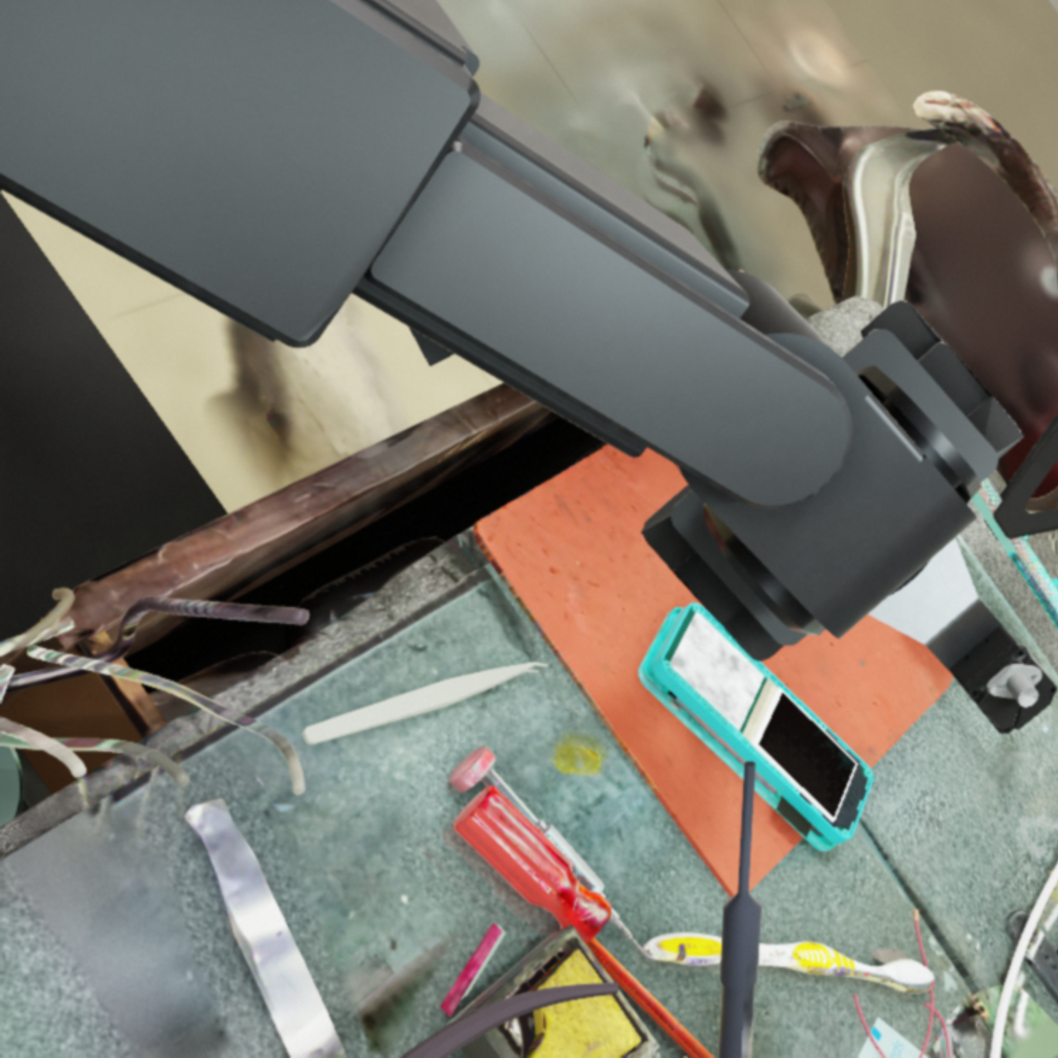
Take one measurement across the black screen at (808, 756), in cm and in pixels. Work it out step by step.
Real size ~ 5.4 cm
Endpoints: (764, 714), (845, 793)
Size in pixels = sqrt((845 - 764)**2 + (793 - 714)**2) = 113 px
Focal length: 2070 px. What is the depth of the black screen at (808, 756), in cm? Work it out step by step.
Distance from the camera = focal length * real size / size in pixels = 2070 * 5.4 / 113 = 98.9 cm
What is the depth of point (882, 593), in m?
0.635
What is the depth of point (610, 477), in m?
0.978
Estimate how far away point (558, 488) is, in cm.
95.0
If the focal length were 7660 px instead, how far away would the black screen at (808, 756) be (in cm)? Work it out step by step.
Distance from the camera = focal length * real size / size in pixels = 7660 * 5.4 / 113 = 366.1 cm
